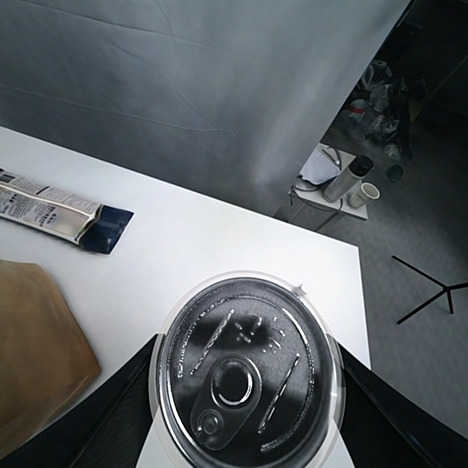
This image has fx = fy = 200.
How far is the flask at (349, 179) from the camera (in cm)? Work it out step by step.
True size ≈ 6.8 cm
Opposite edges: (341, 171), (355, 185)
Size in pixels = sqrt((355 - 341)^2 + (185 - 171)^2) = 20 px
Distance from the camera = focal length * true size / size in pixels = 200 * 6.8 / 20 = 68.0 cm
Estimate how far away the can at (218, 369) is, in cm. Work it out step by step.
True size ≈ 7.2 cm
Opposite edges: (149, 369), (344, 369)
Size in pixels = 344 - 149 = 195 px
Distance from the camera = focal length * true size / size in pixels = 200 * 7.2 / 195 = 7.4 cm
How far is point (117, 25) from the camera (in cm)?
52.4
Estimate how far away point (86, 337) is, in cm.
31.2
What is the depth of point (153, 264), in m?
0.39
